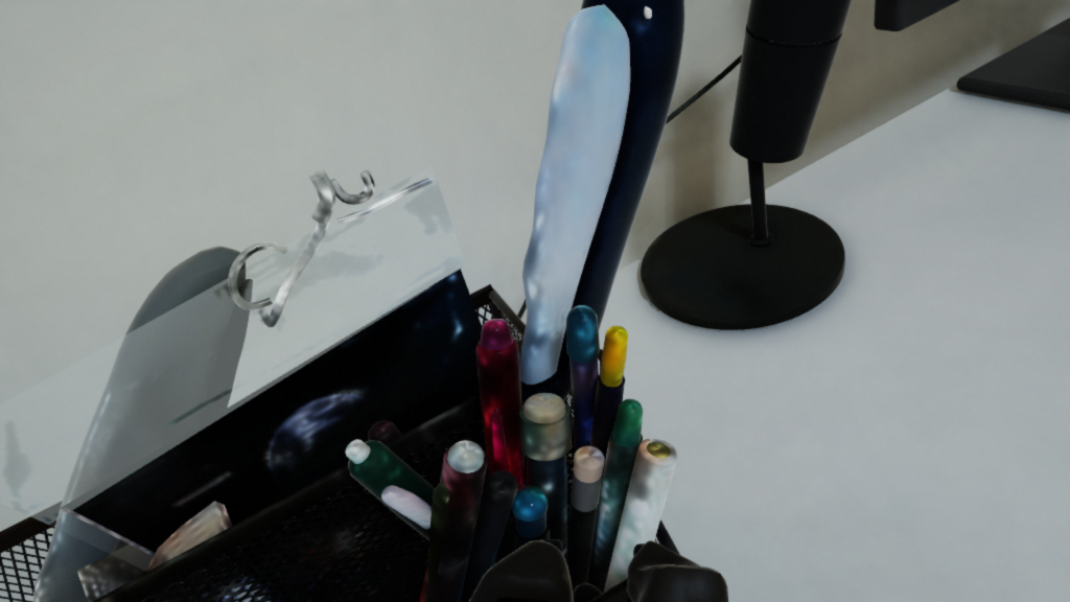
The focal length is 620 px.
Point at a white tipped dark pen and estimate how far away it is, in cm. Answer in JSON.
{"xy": [441, 579], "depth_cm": 15.0}
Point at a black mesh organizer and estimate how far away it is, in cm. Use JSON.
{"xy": [140, 586], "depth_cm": 14.9}
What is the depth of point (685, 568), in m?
0.103
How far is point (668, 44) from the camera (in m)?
0.119
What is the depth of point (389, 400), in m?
0.167
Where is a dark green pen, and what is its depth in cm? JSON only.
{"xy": [400, 499], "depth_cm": 13.9}
